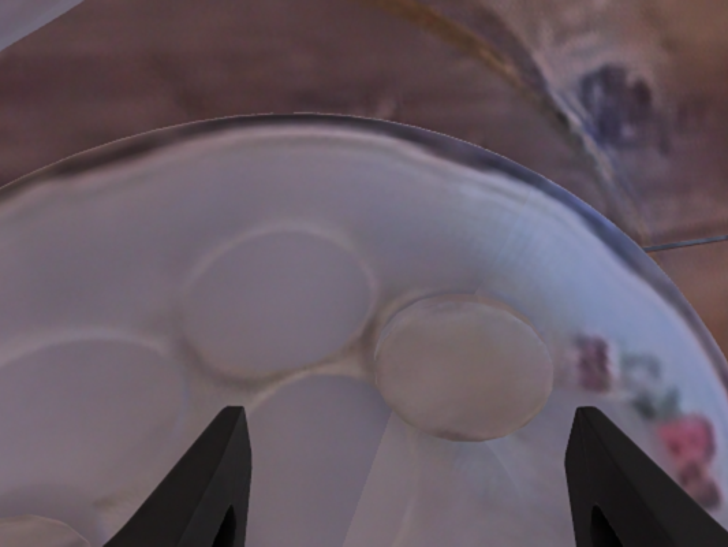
quick check: point (75, 181) or the slice at (474, 365) closer to cam? Answer: point (75, 181)
how far away is point (399, 387) from the camera in this shot
Use m. Leave out the unit. Answer: 0.162
What's the straight distance from point (522, 384) over to the slice at (474, 365)? Use m. Leave out the unit. Answer: 0.013
